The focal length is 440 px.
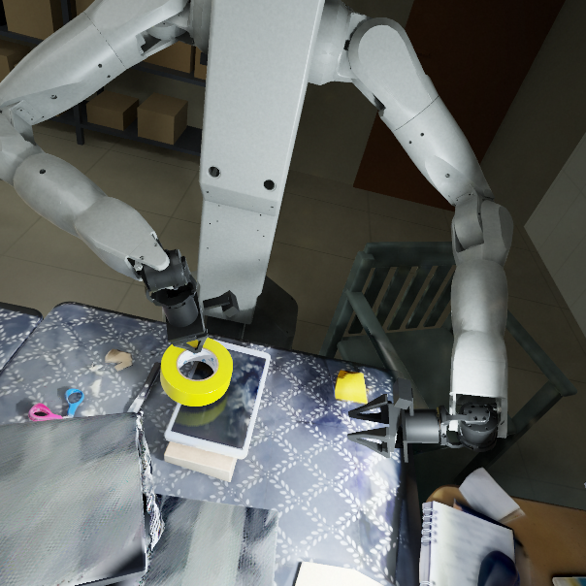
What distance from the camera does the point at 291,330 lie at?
1.618 m

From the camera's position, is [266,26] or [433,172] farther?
[433,172]

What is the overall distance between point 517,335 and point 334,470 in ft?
2.726

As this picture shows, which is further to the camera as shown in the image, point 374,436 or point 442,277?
point 442,277

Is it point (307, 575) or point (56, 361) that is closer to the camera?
point (307, 575)

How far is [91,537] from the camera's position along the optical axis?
39.9cm

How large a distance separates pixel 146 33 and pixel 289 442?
2.927ft

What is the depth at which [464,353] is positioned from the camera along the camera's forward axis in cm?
78.3

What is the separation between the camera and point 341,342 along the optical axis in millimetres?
1522

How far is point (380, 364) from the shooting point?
1.486m

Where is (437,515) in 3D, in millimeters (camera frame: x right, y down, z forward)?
(249, 384, 765)

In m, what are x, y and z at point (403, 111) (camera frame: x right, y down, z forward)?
(0.219, -0.361, 0.873)

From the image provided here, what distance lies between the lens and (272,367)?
103.4 cm

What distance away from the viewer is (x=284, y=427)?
36.55 inches

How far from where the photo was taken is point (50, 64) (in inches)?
31.62

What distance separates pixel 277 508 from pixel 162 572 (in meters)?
0.406

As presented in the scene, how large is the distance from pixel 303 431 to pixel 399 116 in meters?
0.673
